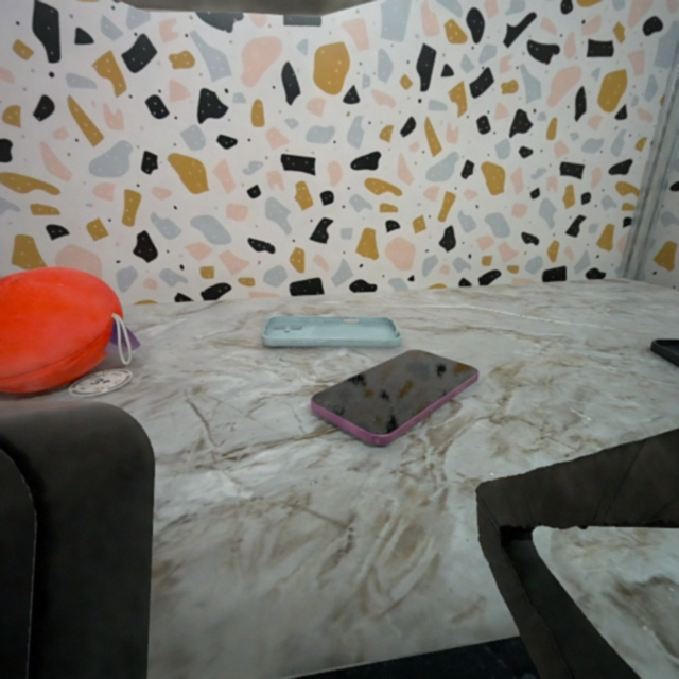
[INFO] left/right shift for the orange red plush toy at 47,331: left: 8.1 inches
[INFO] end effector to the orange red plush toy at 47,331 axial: 7.2 inches
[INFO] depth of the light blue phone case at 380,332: 17.2 inches
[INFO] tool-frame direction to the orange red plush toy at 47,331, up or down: up
